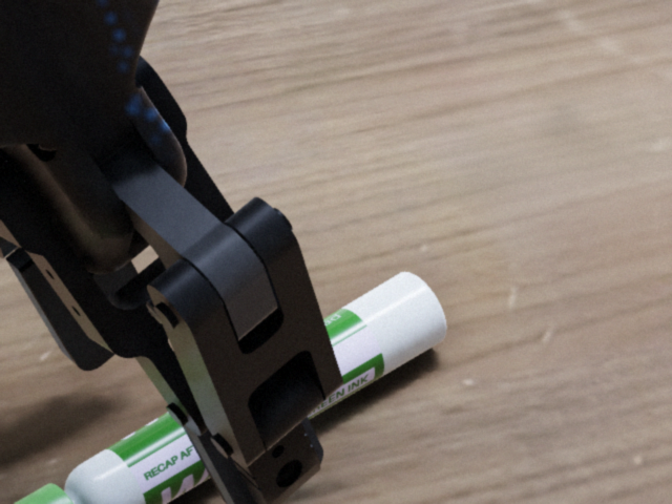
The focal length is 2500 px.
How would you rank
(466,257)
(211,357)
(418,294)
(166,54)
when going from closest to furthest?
1. (211,357)
2. (418,294)
3. (466,257)
4. (166,54)

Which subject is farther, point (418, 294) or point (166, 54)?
point (166, 54)

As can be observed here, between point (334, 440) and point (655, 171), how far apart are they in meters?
0.12

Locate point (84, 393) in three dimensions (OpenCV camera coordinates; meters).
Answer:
(-0.057, 0.032, 0.567)

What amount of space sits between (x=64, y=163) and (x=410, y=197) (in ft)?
0.65

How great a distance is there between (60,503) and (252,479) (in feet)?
0.16

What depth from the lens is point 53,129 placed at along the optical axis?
16.54 inches

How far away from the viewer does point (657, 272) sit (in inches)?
23.01

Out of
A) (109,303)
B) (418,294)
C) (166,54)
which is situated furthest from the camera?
(166,54)

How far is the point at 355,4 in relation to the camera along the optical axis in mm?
678

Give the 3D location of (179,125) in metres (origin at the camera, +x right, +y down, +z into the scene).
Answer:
(-0.029, -0.023, 0.459)

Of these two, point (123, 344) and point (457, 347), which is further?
point (457, 347)

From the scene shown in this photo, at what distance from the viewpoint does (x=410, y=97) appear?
644 millimetres

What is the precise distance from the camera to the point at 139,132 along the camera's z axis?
43.0 cm

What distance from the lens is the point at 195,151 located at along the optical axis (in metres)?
0.63

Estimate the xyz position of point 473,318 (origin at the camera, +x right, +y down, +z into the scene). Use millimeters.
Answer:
(32, 15, 577)

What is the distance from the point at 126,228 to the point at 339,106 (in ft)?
0.70

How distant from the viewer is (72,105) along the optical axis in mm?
419

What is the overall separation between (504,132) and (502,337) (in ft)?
0.25

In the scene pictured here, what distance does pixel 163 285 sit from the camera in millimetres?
418

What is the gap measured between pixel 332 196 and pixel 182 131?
0.518 feet

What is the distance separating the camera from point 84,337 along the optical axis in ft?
1.78

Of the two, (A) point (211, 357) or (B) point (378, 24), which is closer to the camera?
(A) point (211, 357)
